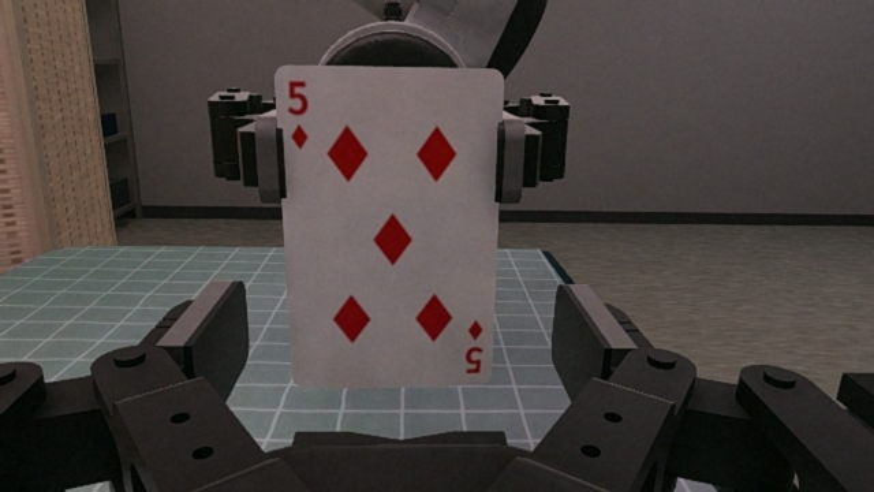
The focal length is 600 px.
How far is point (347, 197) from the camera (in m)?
0.151
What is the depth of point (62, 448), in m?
0.098
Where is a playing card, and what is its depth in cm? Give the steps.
Pixel: (396, 253)
Endpoints: (389, 67), (389, 387)
Apparent span = 387 - 67 = 320 px
True span ≈ 8.5 cm
Distance = focal length · true span / apparent span = 600 · 8.5 / 320 = 15.9 cm
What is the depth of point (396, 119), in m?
0.147
